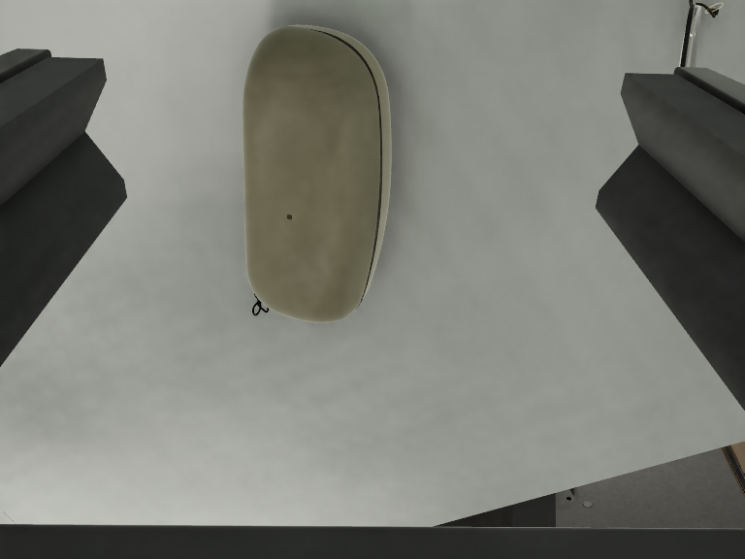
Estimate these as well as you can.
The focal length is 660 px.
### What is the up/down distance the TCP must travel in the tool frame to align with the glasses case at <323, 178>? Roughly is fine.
Down by 0.09 m.

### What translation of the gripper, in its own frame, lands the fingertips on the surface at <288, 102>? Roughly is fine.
Left by 0.03 m, down by 0.05 m, forward by 0.20 m.

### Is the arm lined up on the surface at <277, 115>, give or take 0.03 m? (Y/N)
N.

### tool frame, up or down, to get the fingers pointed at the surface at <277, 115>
Down.

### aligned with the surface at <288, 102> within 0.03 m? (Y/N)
N.

